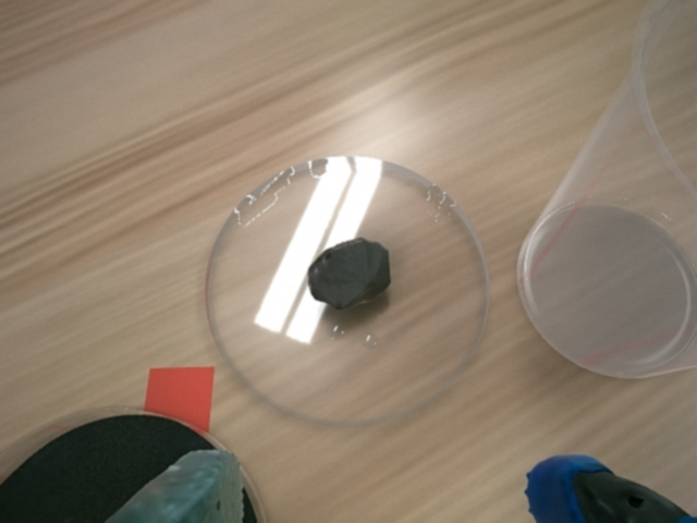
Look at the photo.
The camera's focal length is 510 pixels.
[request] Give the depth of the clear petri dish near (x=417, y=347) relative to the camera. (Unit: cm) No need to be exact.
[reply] About 16cm from the camera.
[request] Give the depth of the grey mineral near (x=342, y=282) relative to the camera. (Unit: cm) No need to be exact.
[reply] About 15cm from the camera.
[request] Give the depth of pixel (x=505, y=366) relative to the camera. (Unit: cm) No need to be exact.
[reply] About 16cm from the camera.
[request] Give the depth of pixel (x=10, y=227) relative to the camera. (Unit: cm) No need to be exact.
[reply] About 18cm from the camera.
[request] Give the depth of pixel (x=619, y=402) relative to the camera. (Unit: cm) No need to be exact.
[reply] About 15cm from the camera.
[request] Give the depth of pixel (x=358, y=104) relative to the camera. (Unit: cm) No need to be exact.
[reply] About 20cm from the camera.
